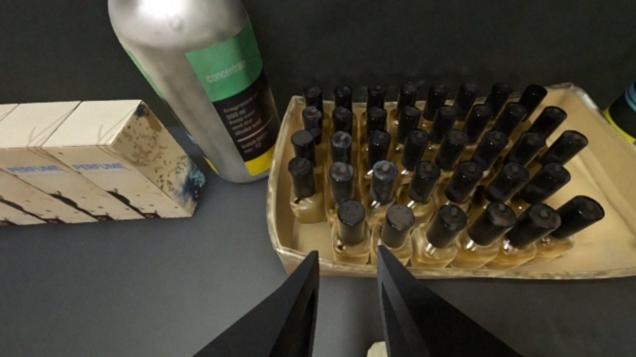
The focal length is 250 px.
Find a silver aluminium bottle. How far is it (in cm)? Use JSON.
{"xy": [207, 62], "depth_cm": 13.8}
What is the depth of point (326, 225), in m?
0.20
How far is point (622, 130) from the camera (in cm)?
22.6
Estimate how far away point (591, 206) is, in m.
0.14
